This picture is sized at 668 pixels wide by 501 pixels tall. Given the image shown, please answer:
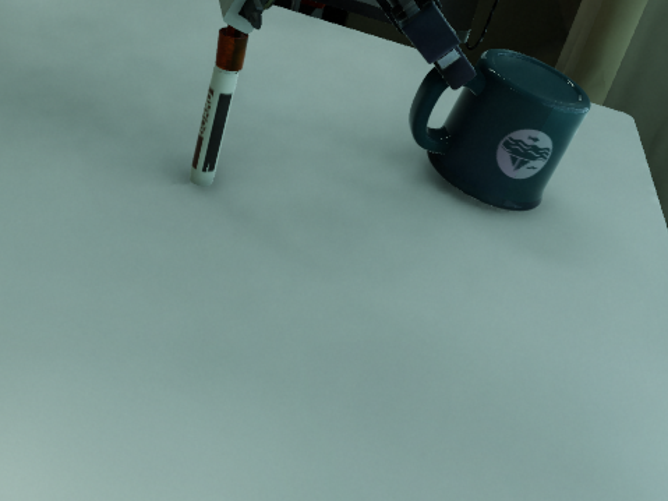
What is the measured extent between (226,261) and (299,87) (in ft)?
1.010

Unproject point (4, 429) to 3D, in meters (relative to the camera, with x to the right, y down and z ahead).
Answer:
(-0.157, 0.085, 0.466)

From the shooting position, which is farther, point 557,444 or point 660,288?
point 660,288

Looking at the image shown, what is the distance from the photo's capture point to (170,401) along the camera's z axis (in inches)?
20.11

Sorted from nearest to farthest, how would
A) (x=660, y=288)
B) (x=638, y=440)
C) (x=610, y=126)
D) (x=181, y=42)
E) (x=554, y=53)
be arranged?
(x=638, y=440)
(x=660, y=288)
(x=181, y=42)
(x=610, y=126)
(x=554, y=53)

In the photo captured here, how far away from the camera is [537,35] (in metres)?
2.508

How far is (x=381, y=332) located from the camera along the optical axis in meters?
0.608

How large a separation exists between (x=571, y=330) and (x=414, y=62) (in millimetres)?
440

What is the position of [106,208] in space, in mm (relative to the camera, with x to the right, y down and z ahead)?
(-151, -28, 647)

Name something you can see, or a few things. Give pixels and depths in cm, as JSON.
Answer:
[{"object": "marker", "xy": [202, 156], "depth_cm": 68.8}, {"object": "dark teal mug", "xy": [479, 148], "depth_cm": 76.7}]

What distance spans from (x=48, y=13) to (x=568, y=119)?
47.7cm

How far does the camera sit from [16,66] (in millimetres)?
788

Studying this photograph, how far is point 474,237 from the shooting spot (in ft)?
2.425

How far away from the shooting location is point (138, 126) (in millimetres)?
755

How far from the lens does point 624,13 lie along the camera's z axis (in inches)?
83.80

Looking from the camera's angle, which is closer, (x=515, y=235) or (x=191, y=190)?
(x=191, y=190)

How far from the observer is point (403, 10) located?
2.178 feet

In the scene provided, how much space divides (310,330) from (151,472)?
15.6 cm
